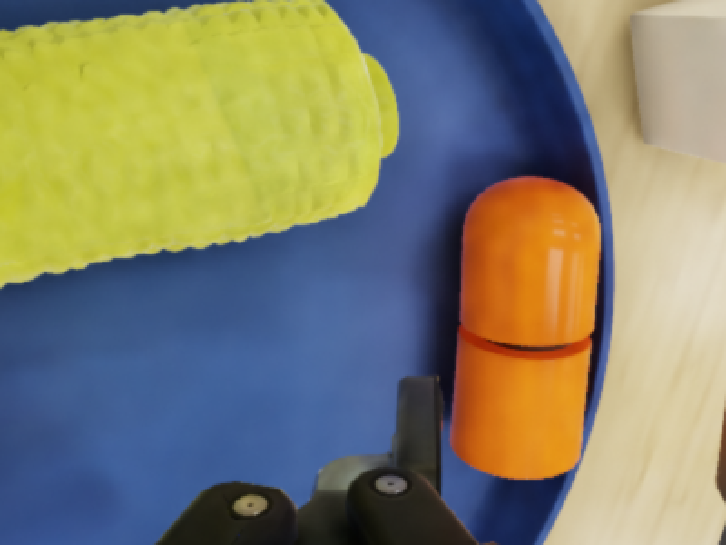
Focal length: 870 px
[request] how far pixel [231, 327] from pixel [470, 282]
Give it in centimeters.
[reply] Approx. 5.5 cm
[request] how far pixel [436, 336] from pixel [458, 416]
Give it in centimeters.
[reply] Approx. 2.2 cm
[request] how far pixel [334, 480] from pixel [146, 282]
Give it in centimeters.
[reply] Approx. 7.8 cm
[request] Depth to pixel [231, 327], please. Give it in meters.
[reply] Approx. 0.199 m
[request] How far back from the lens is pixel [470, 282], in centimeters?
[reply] Approx. 19.7 cm
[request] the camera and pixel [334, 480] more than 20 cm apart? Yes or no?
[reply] No
